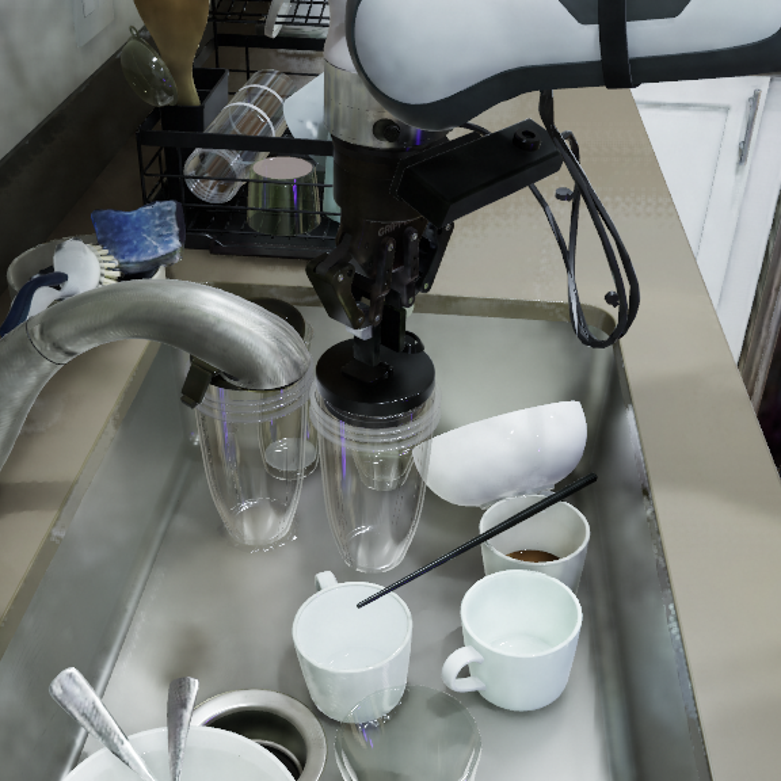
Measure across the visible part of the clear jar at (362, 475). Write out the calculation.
Real size ~ 8.6 cm
Edge pixels: (321, 475), (426, 476)
Size in the image = sqrt((426 - 321)**2 + (476 - 475)**2) = 105 px
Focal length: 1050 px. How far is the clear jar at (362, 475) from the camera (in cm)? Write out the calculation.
Depth = focal length * real size / size in the image = 1050 * 8.6 / 105 = 86.0 cm
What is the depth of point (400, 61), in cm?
52.8
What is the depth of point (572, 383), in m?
1.00
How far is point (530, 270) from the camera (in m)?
1.00
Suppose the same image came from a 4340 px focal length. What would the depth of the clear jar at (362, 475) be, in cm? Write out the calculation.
Depth = focal length * real size / size in the image = 4340 * 8.6 / 105 = 355.5 cm
